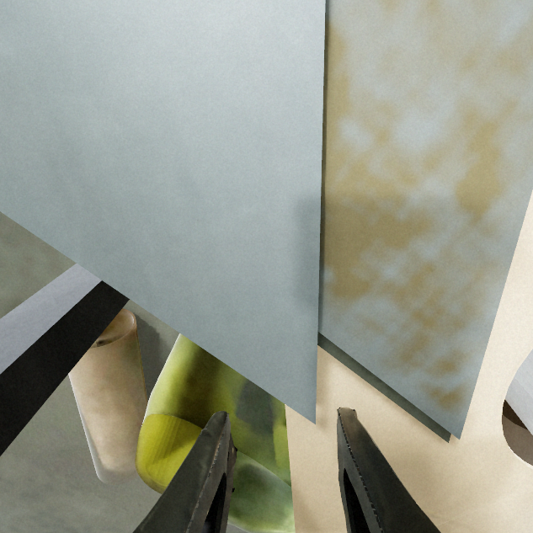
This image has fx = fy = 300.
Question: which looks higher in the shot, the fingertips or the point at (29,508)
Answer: The fingertips.

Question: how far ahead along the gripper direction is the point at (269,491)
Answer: 6.8in.

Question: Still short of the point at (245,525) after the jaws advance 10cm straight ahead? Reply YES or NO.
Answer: YES.

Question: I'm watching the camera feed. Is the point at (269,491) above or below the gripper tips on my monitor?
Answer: Below.

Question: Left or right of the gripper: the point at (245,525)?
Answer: Left.

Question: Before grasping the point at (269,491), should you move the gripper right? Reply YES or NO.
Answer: NO.

